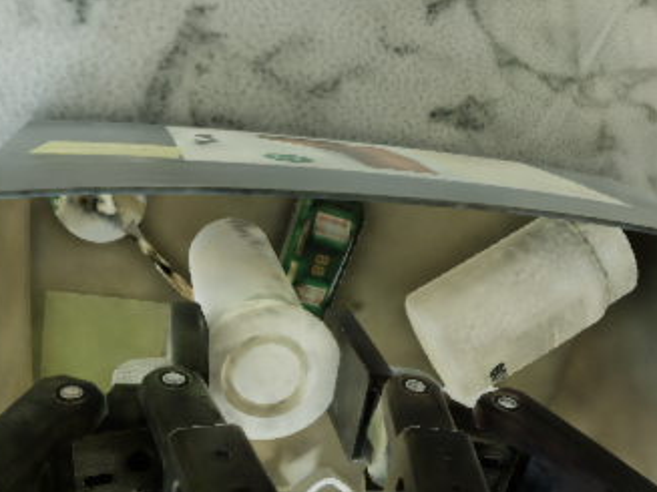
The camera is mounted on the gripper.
How far does the white capped container at (250, 270) lie from the point of view of this shot in inches?
7.1
the depth at point (105, 101) in inches?
10.0
What's the range from the camera to the white pill bottle at (501, 332) in inches?
10.6
Report the depth difference of point (521, 51) with respect to point (358, 370). [inches]
5.8
Given point (441, 262) and point (39, 67), return the one farther from the camera.
point (441, 262)
Give me the difference in range between point (653, 67) and point (45, 254), the first being farther. [inches]
1.9
Let me check the distance from the white capped container at (250, 270) to the white pill bottle at (501, 332). [inches]
5.1
